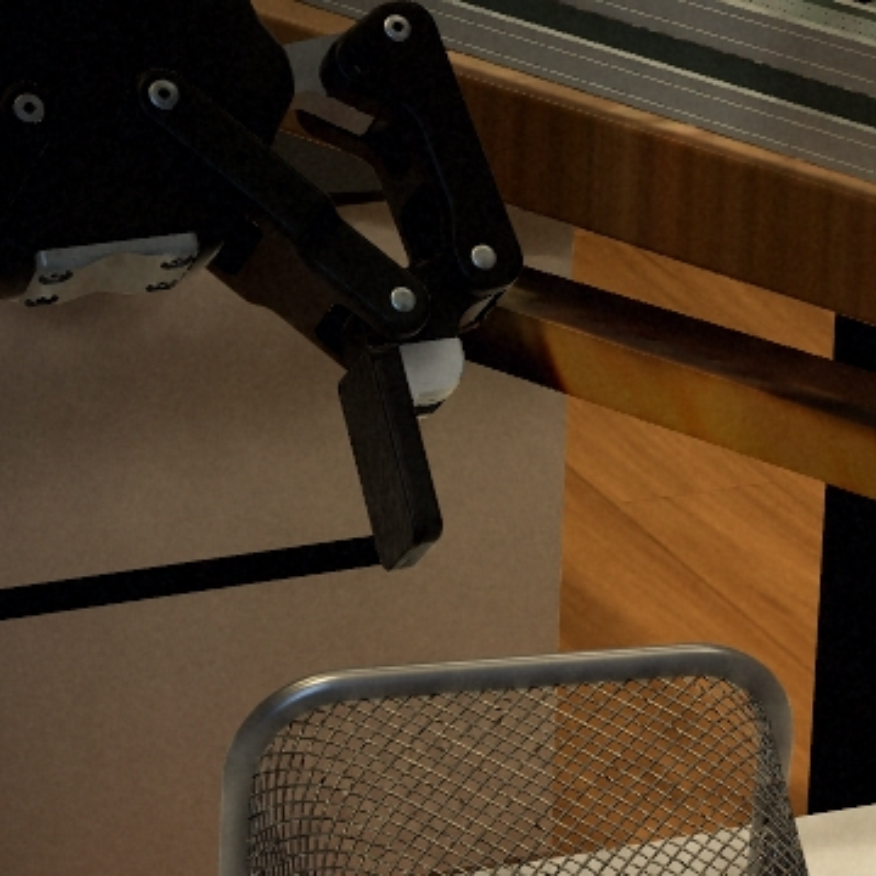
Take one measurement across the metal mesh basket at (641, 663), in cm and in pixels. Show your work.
Real span: about 9.7 cm
Edge pixels: (223, 759), (790, 759)
Span in pixels = 790 - 223 = 567 px
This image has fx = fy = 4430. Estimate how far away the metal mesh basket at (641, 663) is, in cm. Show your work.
Depth = focal length * real span / span in pixels = 4430 * 9.7 / 567 = 75.8 cm
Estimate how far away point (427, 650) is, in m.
2.290
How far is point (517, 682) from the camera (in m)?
0.763
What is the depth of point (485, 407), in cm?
225.5
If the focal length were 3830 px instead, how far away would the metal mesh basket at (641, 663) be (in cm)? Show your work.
Depth = focal length * real span / span in pixels = 3830 * 9.7 / 567 = 65.5 cm
